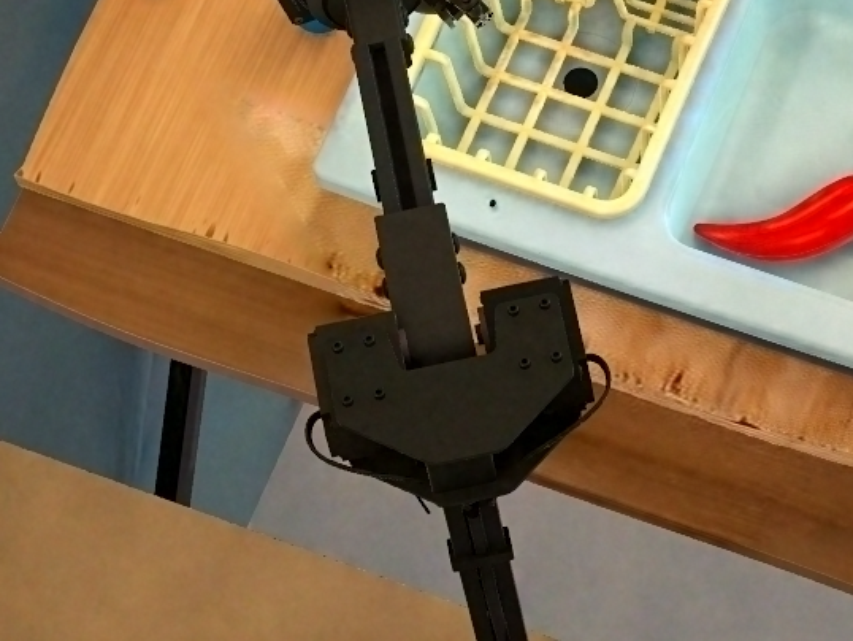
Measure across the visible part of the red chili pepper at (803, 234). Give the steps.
Real size ≈ 2.5 cm
Opposite edges: (794, 206), (810, 256)
Size in pixels = √((810 - 794)² + (256 - 206)²) = 52 px
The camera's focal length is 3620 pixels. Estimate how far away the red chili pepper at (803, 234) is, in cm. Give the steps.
Depth = focal length × real size / size in pixels = 3620 × 2.5 / 52 = 174.0 cm
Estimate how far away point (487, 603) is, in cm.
143.8
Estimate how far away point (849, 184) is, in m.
1.722
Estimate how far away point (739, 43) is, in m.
1.737
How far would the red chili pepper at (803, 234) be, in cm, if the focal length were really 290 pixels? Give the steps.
Depth = focal length × real size / size in pixels = 290 × 2.5 / 52 = 13.9 cm
